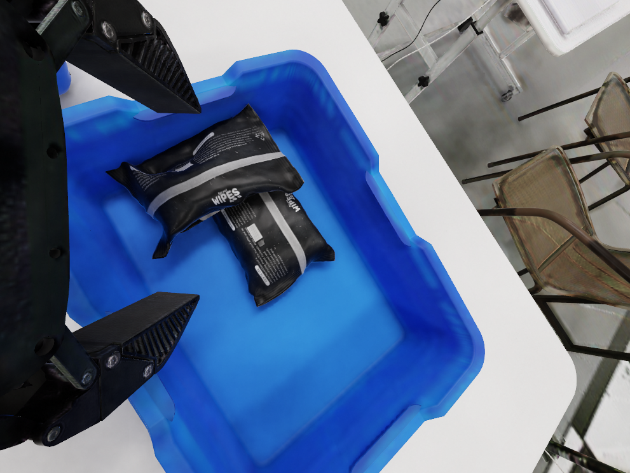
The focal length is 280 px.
closer to viewer the surface at (94, 267) vs the black package seen at (277, 254):
The surface at (94, 267)
the chair seen at (538, 202) z-depth:
37.6 inches
camera-to-surface at (557, 406) distance:
14.5 inches
